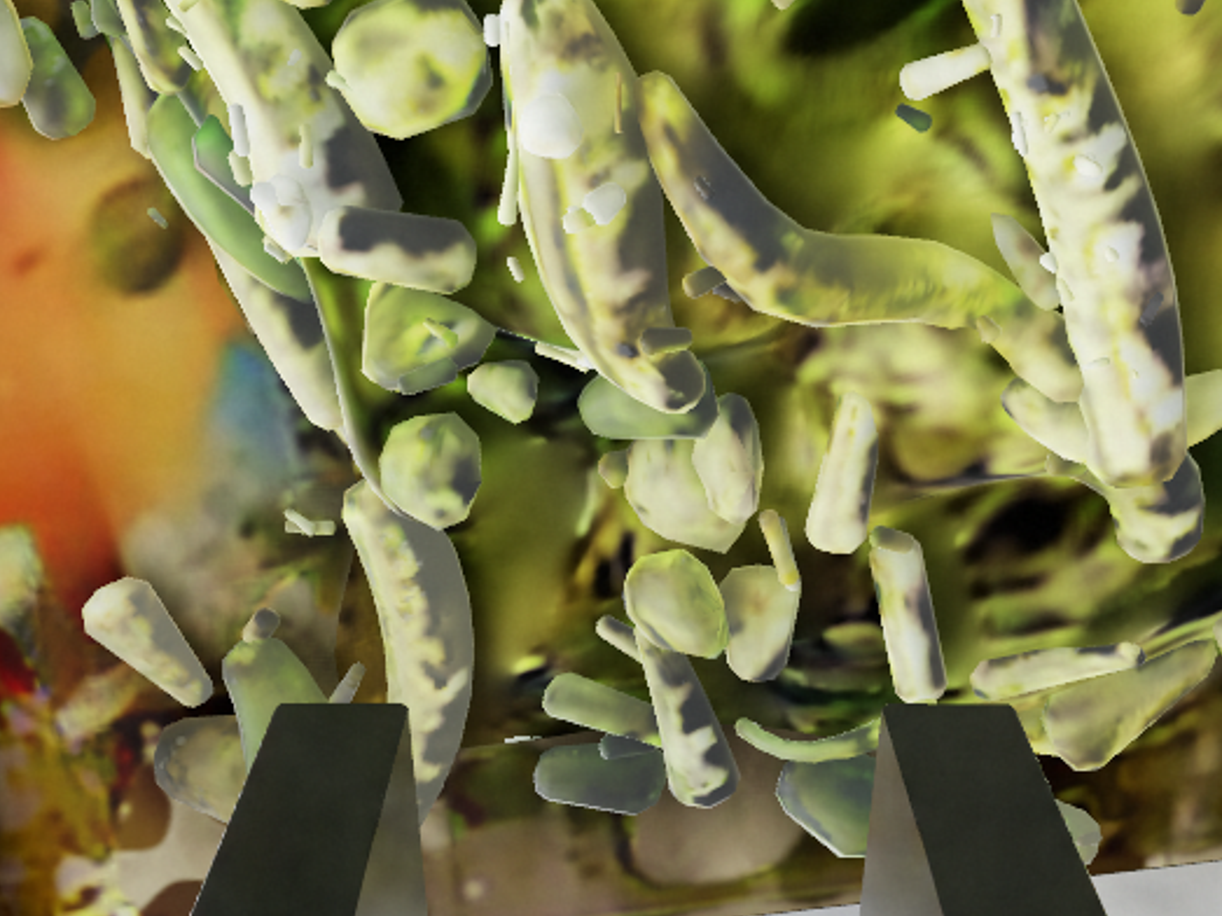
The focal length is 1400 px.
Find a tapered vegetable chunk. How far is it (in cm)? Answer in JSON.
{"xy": [143, 627], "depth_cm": 24.9}
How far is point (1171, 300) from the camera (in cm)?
19.4
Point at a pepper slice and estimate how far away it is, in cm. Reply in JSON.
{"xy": [195, 779], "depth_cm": 25.8}
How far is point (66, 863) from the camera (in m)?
0.273
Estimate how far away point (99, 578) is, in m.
0.256
